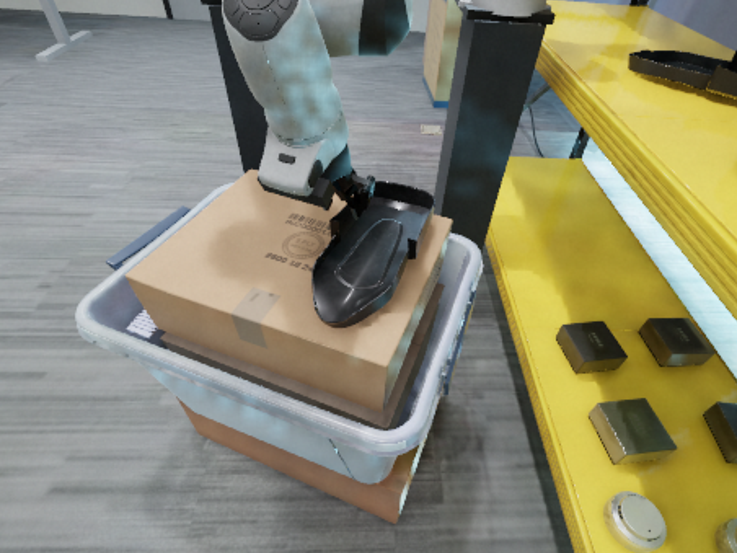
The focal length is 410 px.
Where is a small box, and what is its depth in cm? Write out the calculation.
Location: (623, 423)
Endpoints: (601, 445), (656, 417)
Apparent span = √((656 - 601)² + (445 - 417)²) = 62 px
Actual span ≈ 12.3 cm
Depth = focal length × actual span / apparent span = 410 × 12.3 / 62 = 81.3 cm
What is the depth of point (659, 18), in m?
1.222
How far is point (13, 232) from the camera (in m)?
1.562
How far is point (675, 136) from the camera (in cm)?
62.4
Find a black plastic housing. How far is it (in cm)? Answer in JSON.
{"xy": [369, 252], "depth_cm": 66.6}
